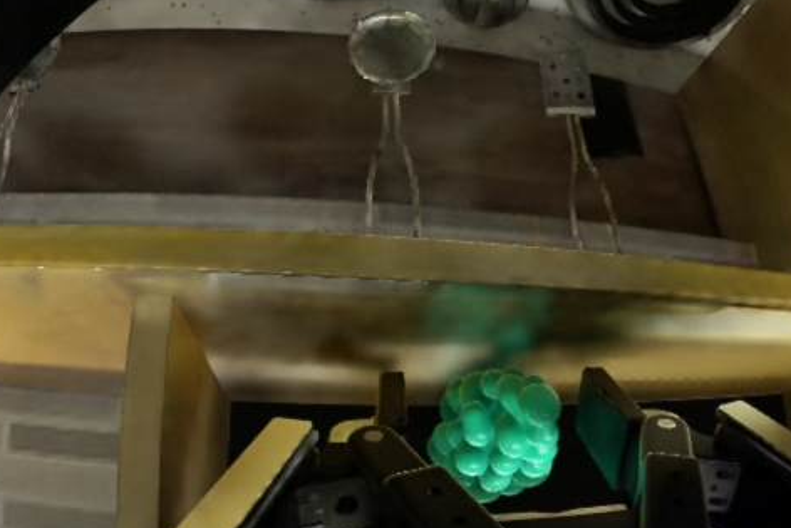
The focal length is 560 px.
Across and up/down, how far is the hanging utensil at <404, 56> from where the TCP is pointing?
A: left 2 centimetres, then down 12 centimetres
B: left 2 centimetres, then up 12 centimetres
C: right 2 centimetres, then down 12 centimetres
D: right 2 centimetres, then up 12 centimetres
B
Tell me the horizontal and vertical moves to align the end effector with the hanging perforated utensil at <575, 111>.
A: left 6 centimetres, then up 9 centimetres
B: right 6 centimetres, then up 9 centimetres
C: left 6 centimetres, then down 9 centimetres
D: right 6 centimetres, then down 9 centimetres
B
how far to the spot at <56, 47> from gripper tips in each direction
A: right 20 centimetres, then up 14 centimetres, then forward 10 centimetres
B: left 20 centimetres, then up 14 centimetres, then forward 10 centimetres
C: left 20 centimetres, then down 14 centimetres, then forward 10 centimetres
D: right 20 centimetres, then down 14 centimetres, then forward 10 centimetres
B
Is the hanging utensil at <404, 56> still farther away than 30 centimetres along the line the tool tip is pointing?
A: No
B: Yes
A
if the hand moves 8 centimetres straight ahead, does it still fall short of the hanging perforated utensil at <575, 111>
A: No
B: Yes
B
